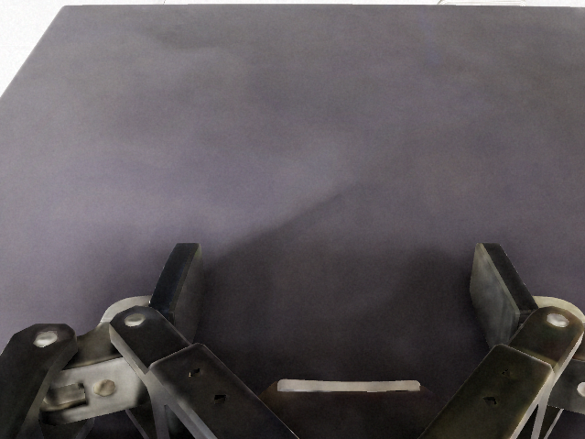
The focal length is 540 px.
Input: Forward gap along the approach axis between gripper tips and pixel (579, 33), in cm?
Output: Looks like 14.5 centimetres.
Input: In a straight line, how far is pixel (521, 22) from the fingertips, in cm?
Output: My estimate: 19.7 centimetres.
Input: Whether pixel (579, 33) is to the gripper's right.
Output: yes
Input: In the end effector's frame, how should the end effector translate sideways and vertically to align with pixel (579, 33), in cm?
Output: It's 13.5 centimetres right and 5.2 centimetres up in the gripper's frame.
